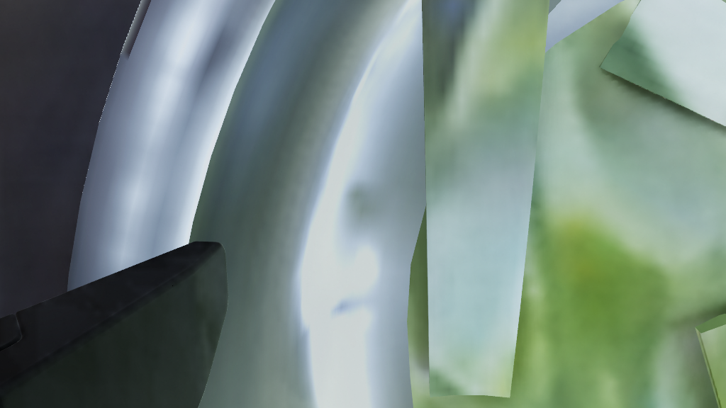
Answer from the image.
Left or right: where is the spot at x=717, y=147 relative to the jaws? right
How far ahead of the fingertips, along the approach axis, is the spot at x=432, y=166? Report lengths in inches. 1.8
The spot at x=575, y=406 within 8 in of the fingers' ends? Yes
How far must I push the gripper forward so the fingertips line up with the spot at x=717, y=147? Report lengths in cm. 5.5
